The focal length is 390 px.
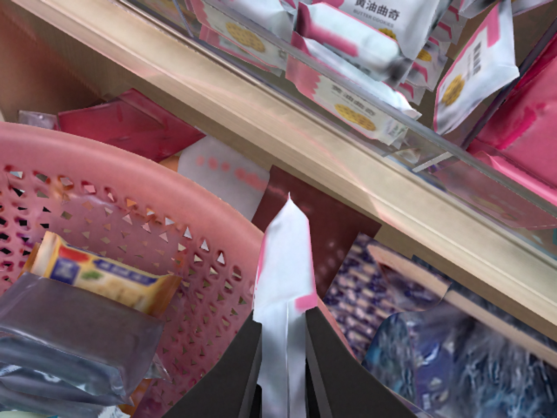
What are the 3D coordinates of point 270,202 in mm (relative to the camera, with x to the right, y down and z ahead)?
(-10, -8, 446)

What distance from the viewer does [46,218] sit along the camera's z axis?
244 mm

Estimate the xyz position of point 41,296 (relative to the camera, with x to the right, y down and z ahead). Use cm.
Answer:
(-12.7, 4.7, 20.7)

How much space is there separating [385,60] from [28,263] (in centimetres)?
25.1

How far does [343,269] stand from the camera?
43.1 centimetres

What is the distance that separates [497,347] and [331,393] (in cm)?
42.6

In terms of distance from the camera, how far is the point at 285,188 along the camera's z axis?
43.5 centimetres

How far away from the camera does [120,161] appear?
0.732 ft

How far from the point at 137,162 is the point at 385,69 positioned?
15.2 cm

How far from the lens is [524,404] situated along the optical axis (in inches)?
16.09

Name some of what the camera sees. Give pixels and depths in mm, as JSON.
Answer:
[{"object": "yellow cracker packet", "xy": [49, 259], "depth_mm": 233}, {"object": "butter cookie packet", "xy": [490, 63], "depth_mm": 202}]

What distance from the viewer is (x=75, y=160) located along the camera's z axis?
221 mm

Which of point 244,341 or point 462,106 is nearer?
point 244,341

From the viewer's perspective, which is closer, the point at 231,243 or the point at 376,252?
the point at 231,243

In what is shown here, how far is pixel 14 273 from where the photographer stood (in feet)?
0.862

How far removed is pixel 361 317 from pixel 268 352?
1.186ft

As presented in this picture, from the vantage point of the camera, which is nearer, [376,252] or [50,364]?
[50,364]

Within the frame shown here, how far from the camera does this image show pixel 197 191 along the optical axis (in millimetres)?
223
